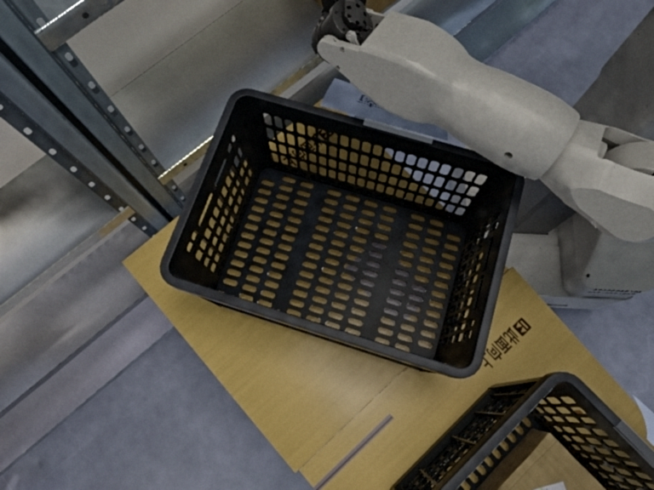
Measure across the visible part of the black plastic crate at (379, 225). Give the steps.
Physical span ≈ 47.8 cm
Opposite edges: (200, 167), (504, 266)
Span in the image = sqrt((504 - 200)^2 + (266 - 167)^2) = 320 px
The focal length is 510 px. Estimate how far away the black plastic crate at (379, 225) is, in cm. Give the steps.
Depth = focal length * physical span / span in the image = 510 * 47.8 / 320 = 76.2 cm
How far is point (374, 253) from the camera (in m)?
1.01
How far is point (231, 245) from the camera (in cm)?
98.4
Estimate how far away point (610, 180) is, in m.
0.59
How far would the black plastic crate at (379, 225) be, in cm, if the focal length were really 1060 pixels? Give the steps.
Depth = focal length * physical span / span in the image = 1060 * 47.8 / 320 = 158.3 cm
